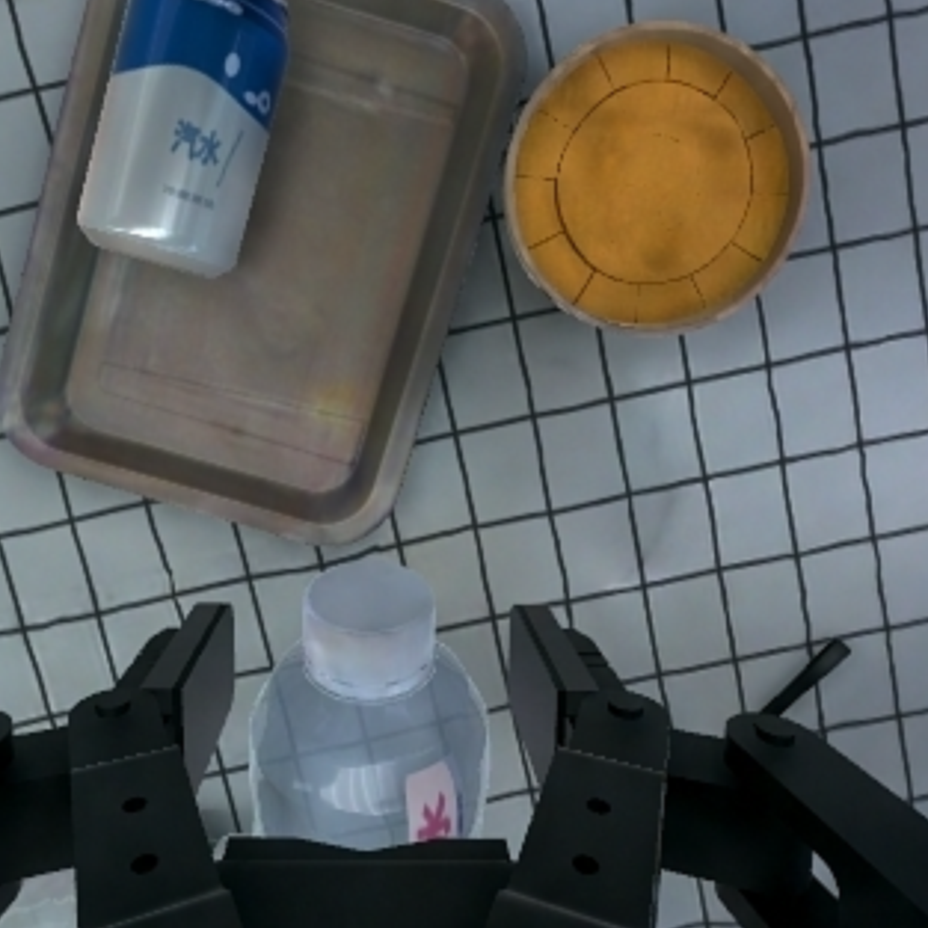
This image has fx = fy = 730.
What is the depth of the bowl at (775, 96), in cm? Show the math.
Physical span ≈ 11.7 cm
Opposite edges: (658, 21), (658, 337)
Span in pixels = 337 - 21 = 316 px
Distance = focal length * physical span / span in pixels = 730 * 11.7 / 316 = 27.0 cm
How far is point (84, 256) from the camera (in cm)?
32.4
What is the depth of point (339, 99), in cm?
32.1
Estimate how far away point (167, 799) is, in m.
0.077
